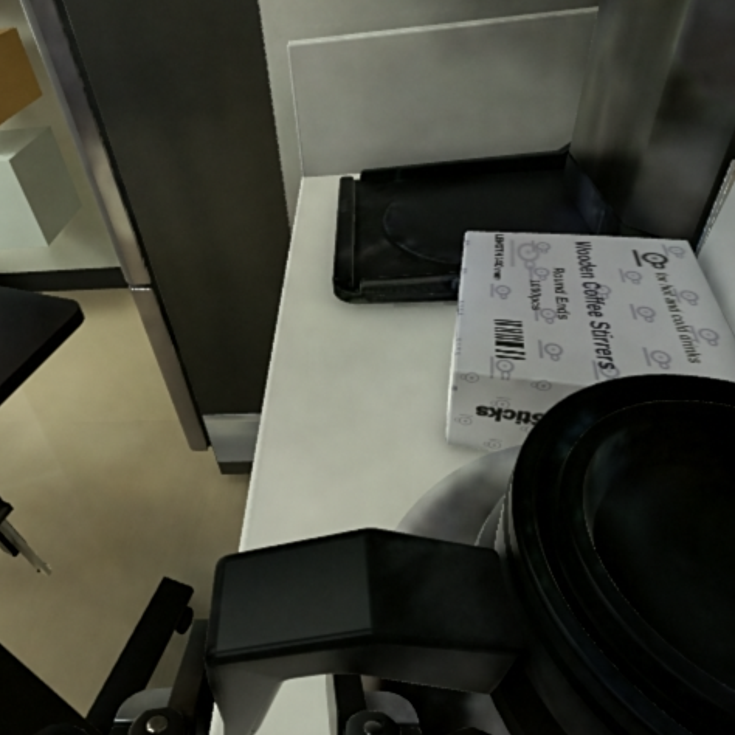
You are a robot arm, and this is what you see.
Moving straight along its axis, the tool tip reaches the level of point x=320, y=408 after 21.0 centimeters.
Viewed through the wrist-mounted camera, point x=673, y=261 is displaced vertically from the gripper's boresight by 13.1 centimeters up.
Distance from the claw tips to point x=382, y=371 is estimated at 24.8 centimeters.
In the pointing direction, the distance still to close between the jaws and point x=673, y=261 is 18.6 centimeters.
To line up with point x=320, y=408, the gripper must shift right.
Viewed through the wrist-mounted camera, point x=320, y=408 is displaced vertically from the gripper's boresight by 3.2 centimeters up.
With the gripper as reference, point x=673, y=261 sits to the right.
